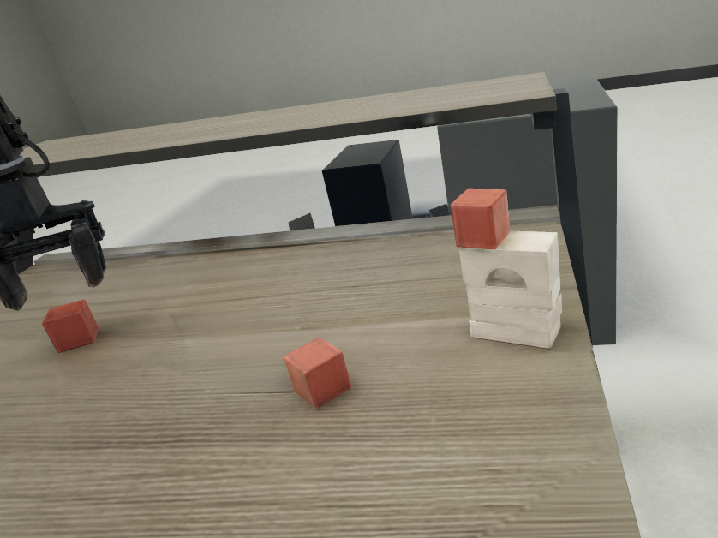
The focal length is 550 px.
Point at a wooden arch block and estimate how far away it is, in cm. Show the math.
Position in the image: (529, 254)
Opposite edges: (460, 258), (558, 262)
Span in pixels = √((558 - 460)² + (262 - 258)²) = 98 px
Actual span ≈ 6.5 cm
Depth = focal length · actual span / span in pixels = 550 · 6.5 / 98 = 36.5 cm
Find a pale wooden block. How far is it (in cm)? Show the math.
Position in the image: (547, 339)
Opposite edges: (471, 336), (558, 332)
Span in pixels = √((558 - 471)² + (336 - 332)²) = 87 px
Actual span ≈ 6.2 cm
Depth = focal length · actual span / span in pixels = 550 · 6.2 / 87 = 39.2 cm
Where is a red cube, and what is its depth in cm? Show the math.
Position in the image: (59, 327)
Opposite edges: (64, 305), (76, 347)
Span in pixels = √((76 - 64)² + (347 - 305)²) = 44 px
Actual span ≈ 4.0 cm
Depth = focal length · actual span / span in pixels = 550 · 4.0 / 44 = 50.0 cm
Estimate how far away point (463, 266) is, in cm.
37.3
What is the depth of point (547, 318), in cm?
36.5
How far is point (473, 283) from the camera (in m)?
0.377
